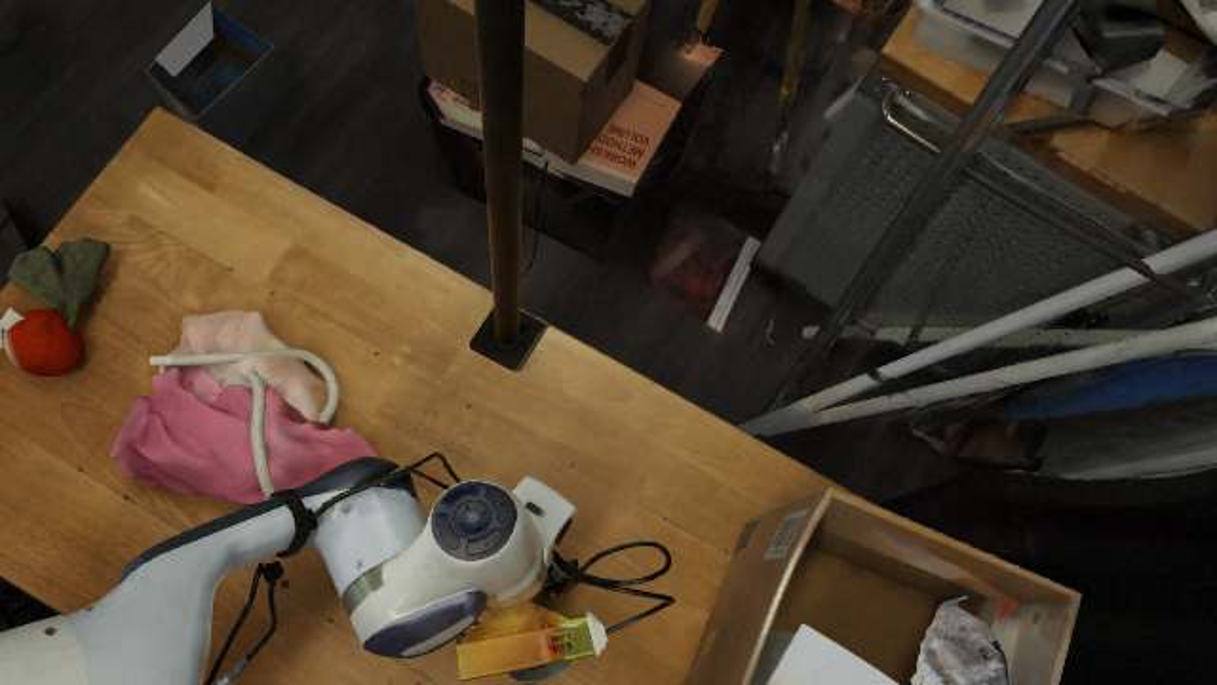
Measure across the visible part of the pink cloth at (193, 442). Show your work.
Actual span: about 15.1 cm
Endpoints: (184, 494), (207, 369)
Span in pixels = sqrt((207 - 184)^2 + (494 - 369)^2) = 127 px
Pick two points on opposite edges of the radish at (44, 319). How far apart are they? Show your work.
Actual span: about 16.9 cm
Endpoints: (31, 372), (64, 241)
Span in pixels = sqrt((64 - 31)^2 + (372 - 241)^2) = 135 px
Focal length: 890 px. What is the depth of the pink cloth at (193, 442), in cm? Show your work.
Distance from the camera = focal length * actual span / span in pixels = 890 * 15.1 / 127 = 105.8 cm
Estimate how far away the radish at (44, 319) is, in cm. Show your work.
Distance from the camera = focal length * actual span / span in pixels = 890 * 16.9 / 135 = 111.4 cm
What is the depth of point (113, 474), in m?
1.09
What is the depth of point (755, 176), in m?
2.29
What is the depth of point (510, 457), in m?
1.14
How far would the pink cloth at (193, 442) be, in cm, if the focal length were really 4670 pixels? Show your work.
Distance from the camera = focal length * actual span / span in pixels = 4670 * 15.1 / 127 = 555.3 cm
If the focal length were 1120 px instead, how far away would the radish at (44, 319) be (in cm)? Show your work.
Distance from the camera = focal length * actual span / span in pixels = 1120 * 16.9 / 135 = 140.2 cm
